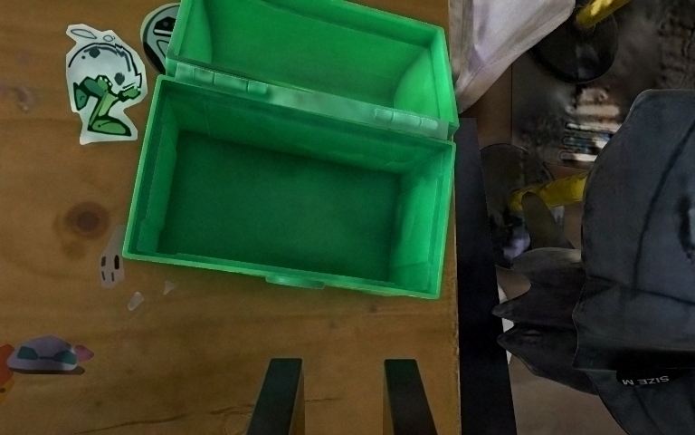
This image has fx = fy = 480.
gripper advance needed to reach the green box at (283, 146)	16cm.
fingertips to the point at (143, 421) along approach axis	12cm.
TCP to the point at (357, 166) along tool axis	18cm.
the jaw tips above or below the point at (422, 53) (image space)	Below.
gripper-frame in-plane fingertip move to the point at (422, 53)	Right by 4cm / up by 11cm.
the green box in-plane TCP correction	Left by 3cm / up by 5cm.
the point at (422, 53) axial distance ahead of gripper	20cm.
